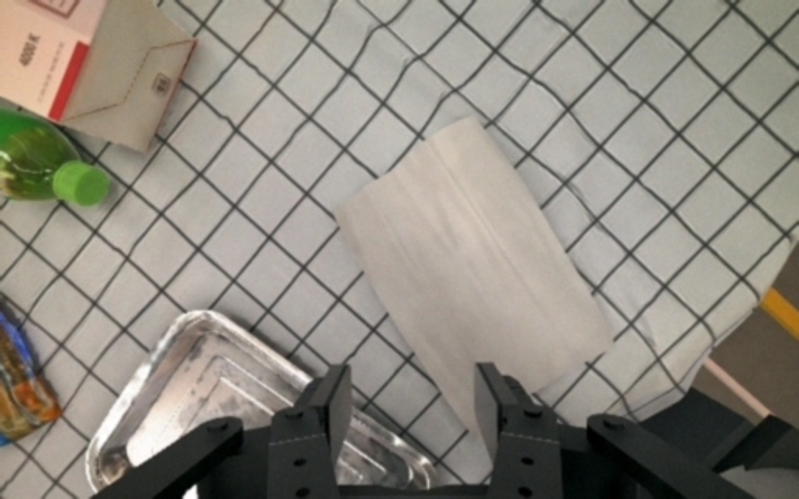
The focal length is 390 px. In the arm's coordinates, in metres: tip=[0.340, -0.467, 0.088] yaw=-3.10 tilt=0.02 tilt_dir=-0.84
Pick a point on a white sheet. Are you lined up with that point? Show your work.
White sheet: pixel (540, 320)
Where the gripper would land: (414, 304)
Offset right in the picture ≈ 0.101 m
Offset up in the picture ≈ -0.015 m
Picture right, in the arm's axes = (cos(yaw), sin(yaw)) = (cos(-3.10), sin(-3.10)) = (-0.999, -0.042)
Picture up, in the arm's axes = (-sin(yaw), cos(yaw)) = (0.042, -0.999)
Move = offset right × picture right + offset up × picture up = 0.101 × (-0.999, -0.042) + (-0.015) × (0.042, -0.999) = (-0.102, 0.011) m
Target = tip + move = (0.340, -0.467) + (-0.102, 0.011) = (0.238, -0.456) m
Distance to move = √((-0.102)² + 0.011²) = 0.103 m
Lined up (within 0.02 m)? 0.103 ≥ 0.02, so no
